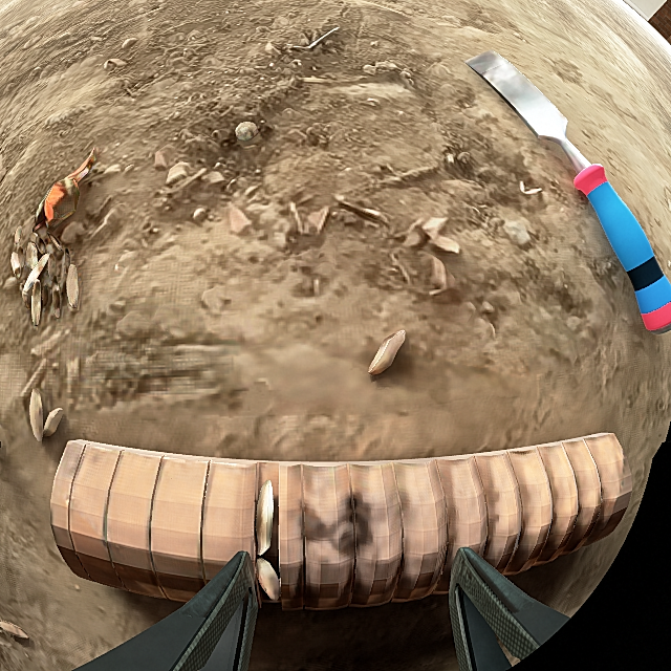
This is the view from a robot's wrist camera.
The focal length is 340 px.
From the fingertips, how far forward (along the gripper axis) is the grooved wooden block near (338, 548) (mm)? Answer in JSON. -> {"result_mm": 19}
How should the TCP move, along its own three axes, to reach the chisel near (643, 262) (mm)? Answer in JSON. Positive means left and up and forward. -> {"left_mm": -210, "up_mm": 105, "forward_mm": 101}
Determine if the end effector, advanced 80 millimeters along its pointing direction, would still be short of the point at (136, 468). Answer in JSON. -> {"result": false}
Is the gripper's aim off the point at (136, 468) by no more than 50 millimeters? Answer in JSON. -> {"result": false}
